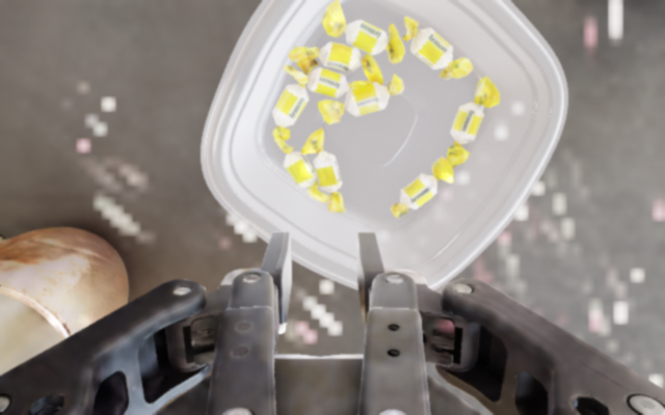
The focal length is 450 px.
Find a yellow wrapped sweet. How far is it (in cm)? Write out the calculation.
Location: (432, 54)
Edges: (406, 28), (464, 76)
Size in the image = √((464 - 406)² + (76 - 28)²) = 75 px
True size ≈ 4.6 cm
Depth = focal length · true size / size in the image = 450 · 4.6 / 75 = 27.6 cm
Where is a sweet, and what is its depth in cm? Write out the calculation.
Location: (326, 181)
Edges: (309, 135), (344, 212)
Size in the image = √((344 - 309)² + (212 - 135)²) = 85 px
True size ≈ 5.4 cm
Depth = focal length · true size / size in the image = 450 · 5.4 / 85 = 28.6 cm
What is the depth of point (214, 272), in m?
0.324
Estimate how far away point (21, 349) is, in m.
0.301
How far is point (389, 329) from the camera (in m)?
0.097
